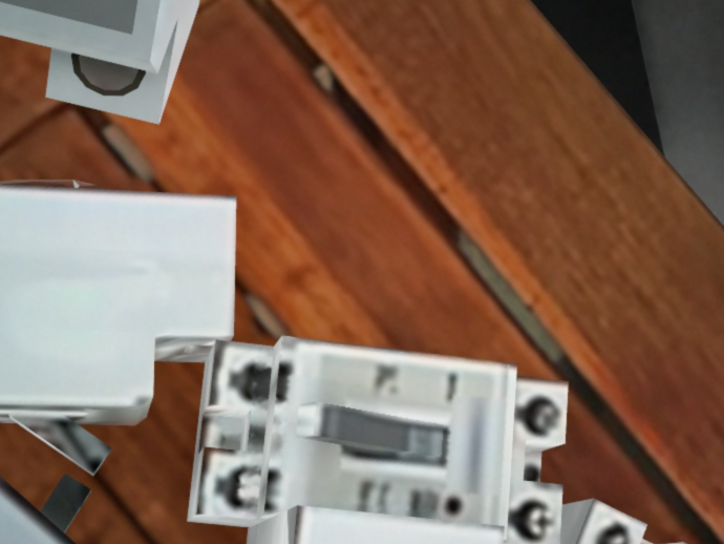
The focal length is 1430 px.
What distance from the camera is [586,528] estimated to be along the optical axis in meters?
0.274

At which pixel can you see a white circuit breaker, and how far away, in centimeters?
[89, 339], 25.9 centimeters

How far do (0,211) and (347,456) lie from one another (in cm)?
7.8

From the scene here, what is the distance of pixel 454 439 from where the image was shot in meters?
0.259

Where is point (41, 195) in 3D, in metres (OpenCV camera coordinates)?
(-0.059, -0.014, 0.263)

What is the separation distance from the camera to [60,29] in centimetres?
12.7

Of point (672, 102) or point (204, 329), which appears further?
point (672, 102)

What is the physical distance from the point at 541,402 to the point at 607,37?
0.437 metres

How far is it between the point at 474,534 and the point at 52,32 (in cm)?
12.4

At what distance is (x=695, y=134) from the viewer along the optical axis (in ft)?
2.260

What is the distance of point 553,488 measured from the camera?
274 millimetres

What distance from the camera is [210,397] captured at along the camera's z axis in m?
0.266

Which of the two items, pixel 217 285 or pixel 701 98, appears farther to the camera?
pixel 701 98

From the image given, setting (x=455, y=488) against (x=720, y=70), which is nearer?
(x=455, y=488)

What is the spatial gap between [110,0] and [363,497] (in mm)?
145

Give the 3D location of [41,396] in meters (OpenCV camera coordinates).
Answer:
(-0.057, 0.022, 0.255)

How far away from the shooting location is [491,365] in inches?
10.36

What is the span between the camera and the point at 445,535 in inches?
8.79
